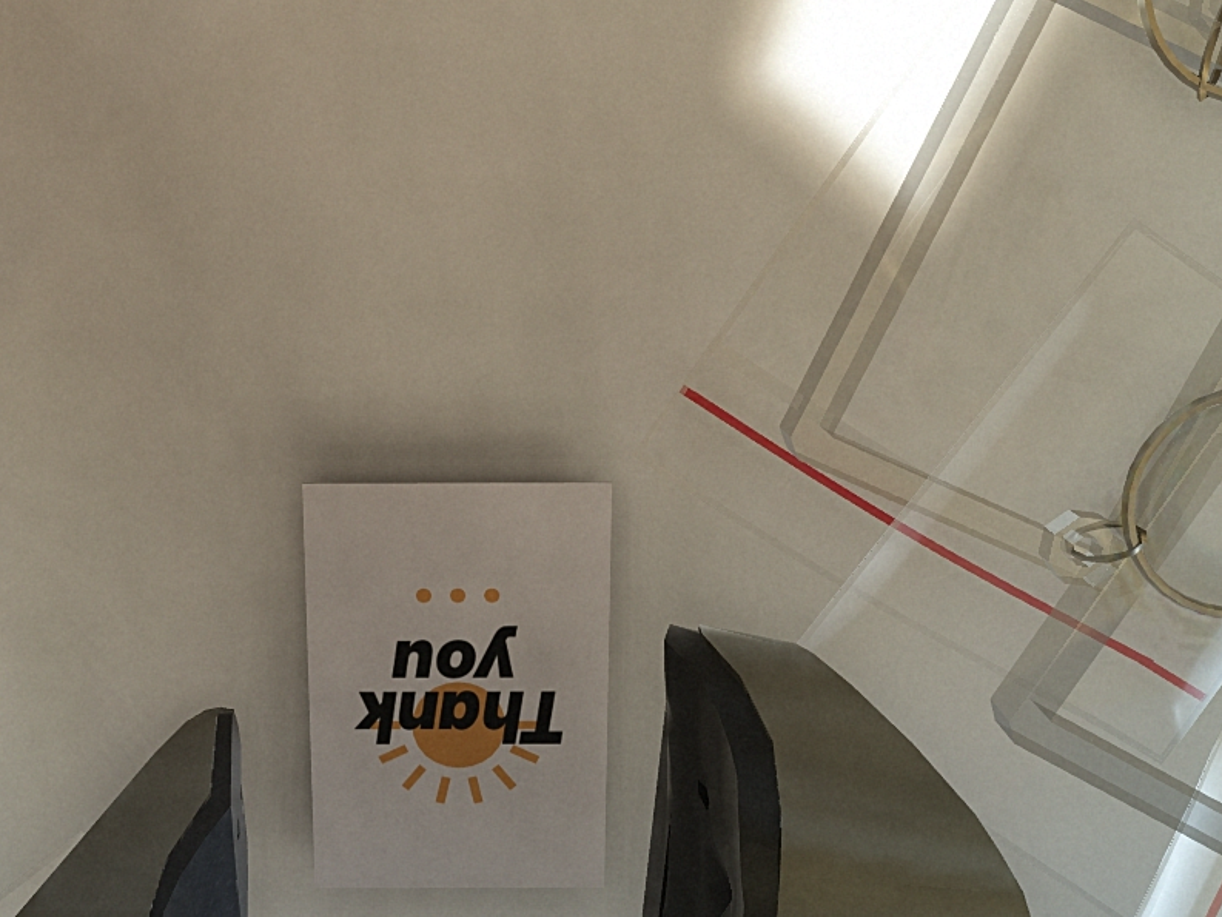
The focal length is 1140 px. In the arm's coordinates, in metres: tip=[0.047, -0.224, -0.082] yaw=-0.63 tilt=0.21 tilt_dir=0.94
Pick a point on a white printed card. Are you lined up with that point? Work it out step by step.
White printed card: at (404, 774)
Going straight down, the gripper lands at: (445, 688)
Gap right in the picture ~ -0.005 m
Gap up in the picture ~ -0.012 m
Picture right, in the arm's axes = (cos(yaw), sin(yaw)) = (cos(-0.63), sin(-0.63)) = (0.808, -0.589)
Picture up, in the arm's axes = (-sin(yaw), cos(yaw)) = (0.589, 0.808)
Move = gap right * picture right + gap up * picture up = -0.005 * (0.808, -0.589) + (-0.012) * (0.589, 0.808) = (-0.011, -0.007) m
Goal = tip + move = (0.047, -0.224) + (-0.011, -0.007) = (0.036, -0.231) m
Distance to move = sqrt((-0.011)**2 + (-0.007)**2) = 0.013 m
Lined up (within 0.02 m)? 0.013 < 0.02, so yes
